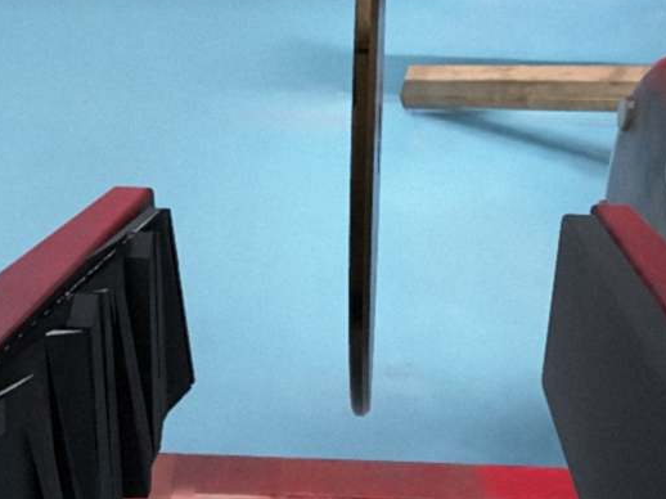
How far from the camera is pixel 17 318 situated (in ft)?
0.183

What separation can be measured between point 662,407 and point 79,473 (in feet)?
0.125

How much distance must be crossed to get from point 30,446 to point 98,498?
12 millimetres

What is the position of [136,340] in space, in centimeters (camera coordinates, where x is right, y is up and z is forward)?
(-1.6, -0.8, 7.2)

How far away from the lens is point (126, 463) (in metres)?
0.069

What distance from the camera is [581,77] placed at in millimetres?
1060

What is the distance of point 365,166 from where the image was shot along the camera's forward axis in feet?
0.356

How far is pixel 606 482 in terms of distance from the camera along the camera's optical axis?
0.199 feet

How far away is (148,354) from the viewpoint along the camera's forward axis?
0.072 metres

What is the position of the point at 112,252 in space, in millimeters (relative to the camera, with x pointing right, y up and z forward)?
(-17, 0, 67)

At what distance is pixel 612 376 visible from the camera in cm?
6.1

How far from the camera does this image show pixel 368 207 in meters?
0.110
